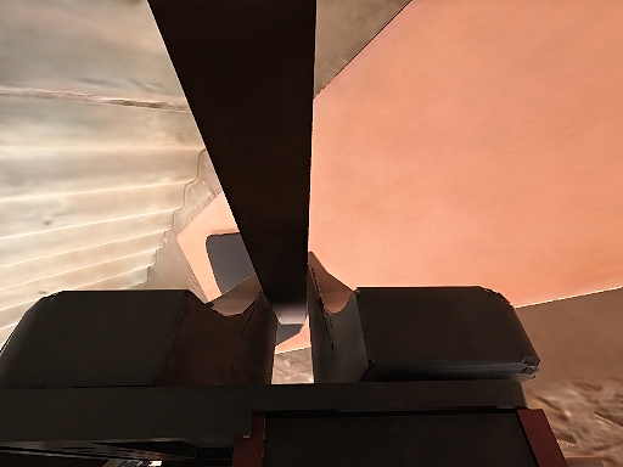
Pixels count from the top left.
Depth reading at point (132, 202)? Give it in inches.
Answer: Roughly 18.1 in.
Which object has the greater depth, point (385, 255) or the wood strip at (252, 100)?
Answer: Point (385, 255).
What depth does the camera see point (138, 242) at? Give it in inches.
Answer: Roughly 22.7 in.
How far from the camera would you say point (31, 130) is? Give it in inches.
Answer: Roughly 11.0 in.
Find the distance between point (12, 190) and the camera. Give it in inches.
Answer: Roughly 12.6 in.
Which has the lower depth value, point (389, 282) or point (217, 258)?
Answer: Point (389, 282).
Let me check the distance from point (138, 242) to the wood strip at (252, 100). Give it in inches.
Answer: Roughly 25.2 in.
